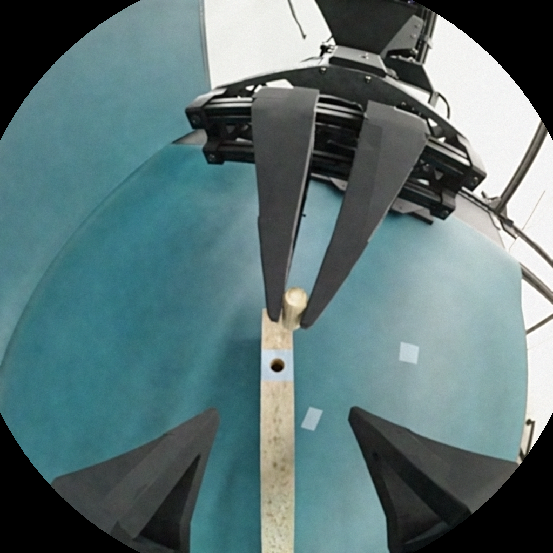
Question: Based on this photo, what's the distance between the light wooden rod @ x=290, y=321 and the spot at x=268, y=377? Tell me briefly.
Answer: roughly 4.5 centimeters

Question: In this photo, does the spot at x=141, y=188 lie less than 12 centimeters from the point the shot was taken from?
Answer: No.

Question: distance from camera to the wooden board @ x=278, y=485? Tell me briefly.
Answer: Around 6.8 centimeters.

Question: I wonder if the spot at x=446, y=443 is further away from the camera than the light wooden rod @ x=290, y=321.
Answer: Yes.

